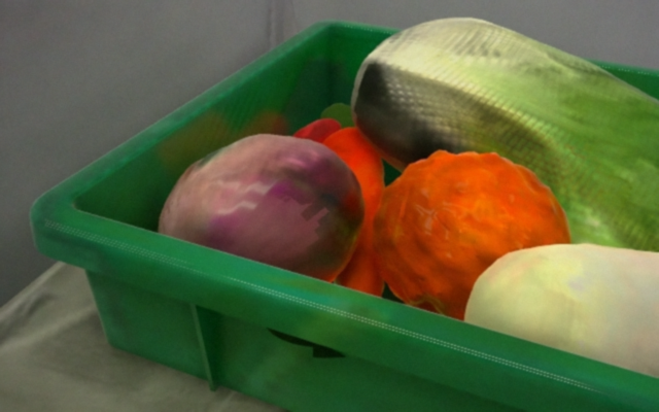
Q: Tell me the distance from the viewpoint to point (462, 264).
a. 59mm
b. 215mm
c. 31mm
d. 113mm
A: b
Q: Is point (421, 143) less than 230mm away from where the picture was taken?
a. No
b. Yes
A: a
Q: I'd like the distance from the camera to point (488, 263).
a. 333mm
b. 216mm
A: b
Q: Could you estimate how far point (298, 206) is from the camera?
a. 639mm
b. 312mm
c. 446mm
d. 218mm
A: d
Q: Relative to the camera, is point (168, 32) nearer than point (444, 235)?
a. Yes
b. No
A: b
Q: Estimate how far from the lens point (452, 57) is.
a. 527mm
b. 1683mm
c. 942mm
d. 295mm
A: d
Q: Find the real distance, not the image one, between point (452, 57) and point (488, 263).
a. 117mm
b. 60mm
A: a
